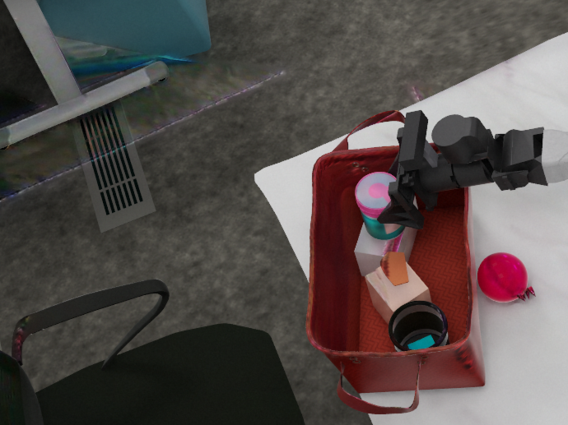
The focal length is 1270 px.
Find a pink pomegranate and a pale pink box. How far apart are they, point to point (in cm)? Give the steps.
Pink pomegranate: at (509, 282), depth ~ 196.3 cm
Pale pink box: at (390, 288), depth ~ 195.0 cm
Gap in the image plane ~ 18.6 cm
Depth gap = 196.3 - 195.0 = 1.3 cm
Total distance = sqrt(gap in the image plane**2 + depth gap**2) = sqrt(18.6**2 + 1.3**2) = 18.6 cm
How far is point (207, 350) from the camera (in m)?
2.383
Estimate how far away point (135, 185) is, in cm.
322.6
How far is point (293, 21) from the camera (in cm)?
351.3
